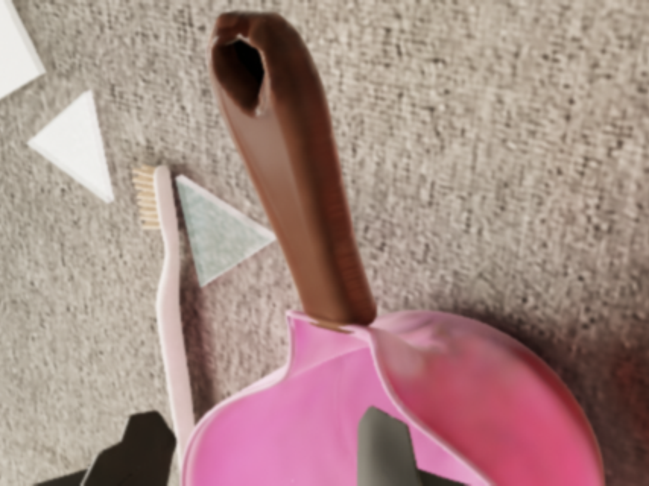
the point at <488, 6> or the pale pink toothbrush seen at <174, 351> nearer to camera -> The point at <488, 6>.
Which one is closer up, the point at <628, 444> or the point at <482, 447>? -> The point at <482, 447>.
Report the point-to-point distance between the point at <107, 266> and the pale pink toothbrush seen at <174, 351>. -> Approx. 6.1 centimetres.
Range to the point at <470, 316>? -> Approx. 38.8 centimetres.
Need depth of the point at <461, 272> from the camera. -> Approx. 38.2 centimetres.
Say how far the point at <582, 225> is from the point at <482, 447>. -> Approx. 9.7 centimetres.
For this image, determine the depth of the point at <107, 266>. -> Approx. 49.3 centimetres.
